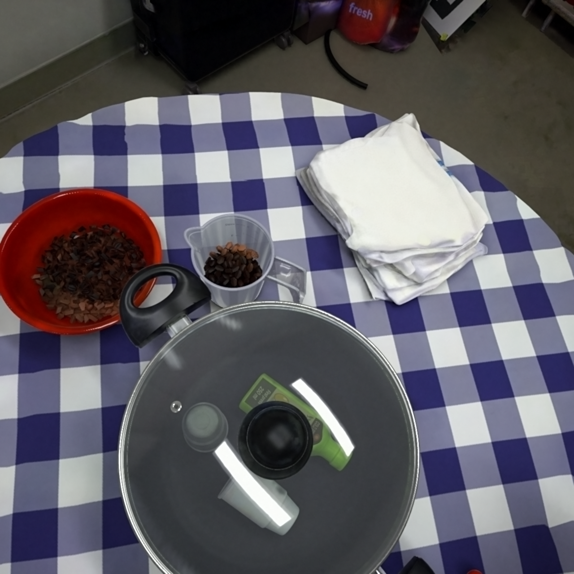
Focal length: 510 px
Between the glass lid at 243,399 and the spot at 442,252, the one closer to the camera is the glass lid at 243,399.
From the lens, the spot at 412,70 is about 170.3cm away.
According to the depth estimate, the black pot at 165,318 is 45.3cm from the camera.
